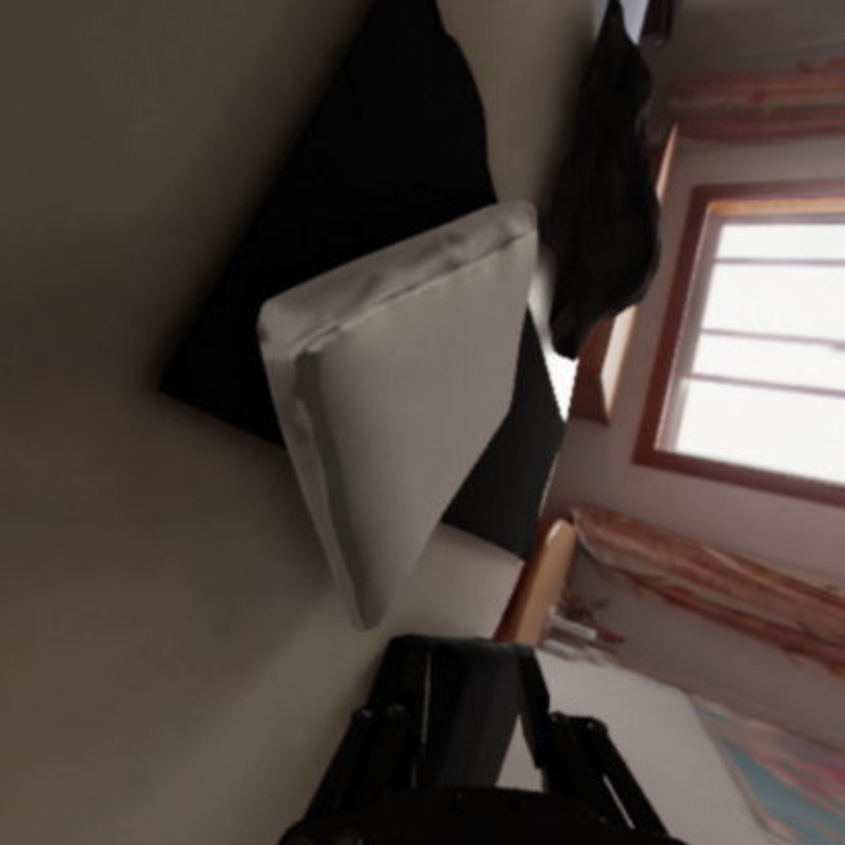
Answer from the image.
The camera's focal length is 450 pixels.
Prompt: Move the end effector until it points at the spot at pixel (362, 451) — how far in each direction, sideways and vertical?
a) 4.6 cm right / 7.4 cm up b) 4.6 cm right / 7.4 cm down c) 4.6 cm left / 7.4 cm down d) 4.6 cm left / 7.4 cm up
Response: d) 4.6 cm left / 7.4 cm up

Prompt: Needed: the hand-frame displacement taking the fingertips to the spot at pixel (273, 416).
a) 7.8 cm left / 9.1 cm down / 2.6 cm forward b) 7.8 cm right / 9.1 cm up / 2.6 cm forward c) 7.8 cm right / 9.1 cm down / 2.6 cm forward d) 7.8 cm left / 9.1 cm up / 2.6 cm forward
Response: d) 7.8 cm left / 9.1 cm up / 2.6 cm forward

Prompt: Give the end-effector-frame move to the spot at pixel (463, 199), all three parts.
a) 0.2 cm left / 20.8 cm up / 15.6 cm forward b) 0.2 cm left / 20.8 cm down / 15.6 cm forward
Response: a) 0.2 cm left / 20.8 cm up / 15.6 cm forward

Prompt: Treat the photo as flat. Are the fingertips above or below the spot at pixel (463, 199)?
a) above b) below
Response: b) below

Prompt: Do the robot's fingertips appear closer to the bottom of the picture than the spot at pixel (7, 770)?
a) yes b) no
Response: b) no

